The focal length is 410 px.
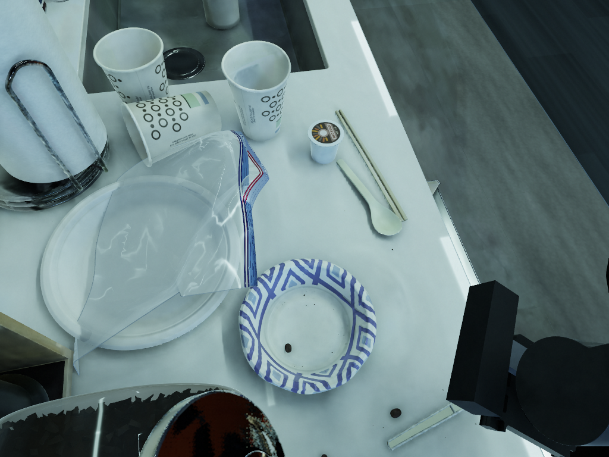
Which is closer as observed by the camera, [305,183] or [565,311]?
[305,183]

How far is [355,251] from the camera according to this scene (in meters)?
0.536

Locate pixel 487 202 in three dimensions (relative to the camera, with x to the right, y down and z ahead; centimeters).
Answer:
(72.6, -10.5, 163.5)

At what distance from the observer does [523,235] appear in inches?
61.52

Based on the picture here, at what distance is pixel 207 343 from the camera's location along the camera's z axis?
0.469 m

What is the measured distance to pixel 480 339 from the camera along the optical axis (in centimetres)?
28.6

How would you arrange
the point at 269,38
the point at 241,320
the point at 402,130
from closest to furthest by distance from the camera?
the point at 241,320
the point at 402,130
the point at 269,38

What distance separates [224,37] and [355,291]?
797 mm

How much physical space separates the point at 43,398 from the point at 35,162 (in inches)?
10.51

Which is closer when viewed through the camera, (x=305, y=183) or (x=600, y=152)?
(x=305, y=183)

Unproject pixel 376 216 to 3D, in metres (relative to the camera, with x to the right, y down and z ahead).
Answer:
(0.098, -0.016, 0.558)

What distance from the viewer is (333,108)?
663 millimetres

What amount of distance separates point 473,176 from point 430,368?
140.0cm

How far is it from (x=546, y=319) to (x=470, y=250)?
332mm

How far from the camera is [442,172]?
1701mm

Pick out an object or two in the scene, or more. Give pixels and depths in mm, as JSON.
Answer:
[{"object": "upright paper cup", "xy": [139, 76], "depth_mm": 536}, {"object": "paper towel holder", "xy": [10, 185], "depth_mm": 536}, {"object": "wooden chopsticks", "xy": [394, 200], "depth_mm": 574}, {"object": "nearly empty bowl", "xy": [314, 294], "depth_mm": 503}, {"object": "clear zip bag", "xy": [200, 218], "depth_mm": 451}]

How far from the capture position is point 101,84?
0.812 metres

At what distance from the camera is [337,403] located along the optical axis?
44.3 centimetres
